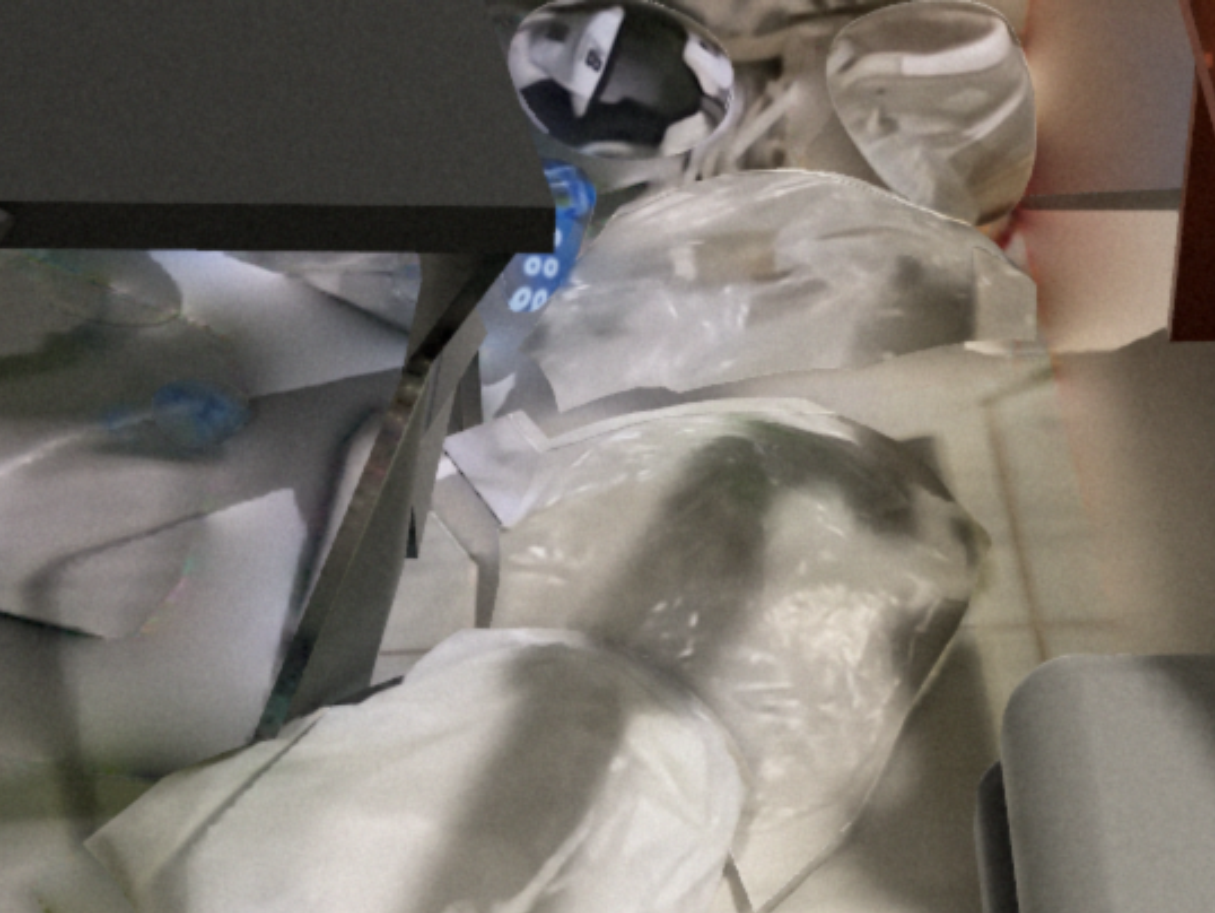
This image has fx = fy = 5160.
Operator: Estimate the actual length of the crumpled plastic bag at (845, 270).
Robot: Maybe 0.27 m.
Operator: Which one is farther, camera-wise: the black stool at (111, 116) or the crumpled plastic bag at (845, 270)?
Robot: The crumpled plastic bag, it's more distant.
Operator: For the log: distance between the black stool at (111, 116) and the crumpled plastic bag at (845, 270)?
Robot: ~0.58 m
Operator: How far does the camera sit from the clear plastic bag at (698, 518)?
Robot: 2.85 m or so.
